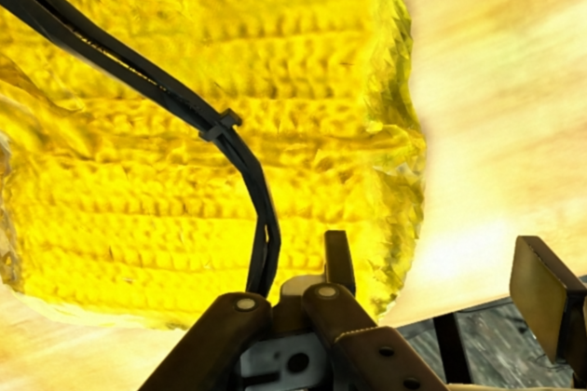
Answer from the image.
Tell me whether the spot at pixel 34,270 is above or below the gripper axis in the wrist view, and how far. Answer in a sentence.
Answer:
In the gripper frame, the spot at pixel 34,270's up/down displacement from the approach line is 0.04m down.
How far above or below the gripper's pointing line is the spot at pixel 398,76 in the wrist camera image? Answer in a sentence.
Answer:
The up/down offset of the spot at pixel 398,76 from the tool axis, in the tool frame, is 0.06m up.
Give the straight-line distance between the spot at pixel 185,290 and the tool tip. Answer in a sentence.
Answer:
The gap between the jaw tips and the spot at pixel 185,290 is about 0.12m.
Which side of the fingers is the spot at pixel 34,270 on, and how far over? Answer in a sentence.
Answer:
Compared with the fingertips, the spot at pixel 34,270 sits off to the side by 0.17m left.
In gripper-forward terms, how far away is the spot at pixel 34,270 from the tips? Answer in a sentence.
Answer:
Along the tool axis, the spot at pixel 34,270 sits beyond the tool tip by 0.05m.
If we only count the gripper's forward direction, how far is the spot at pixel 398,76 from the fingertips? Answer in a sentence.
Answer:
To be level with the spot at pixel 398,76, the gripper must still advance 0.03m.
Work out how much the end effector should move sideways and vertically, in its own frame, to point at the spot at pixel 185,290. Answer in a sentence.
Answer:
In the gripper's frame, pointing the fingers straight at the spot at pixel 185,290 calls for a shift of 0.10m left and 0.05m down.
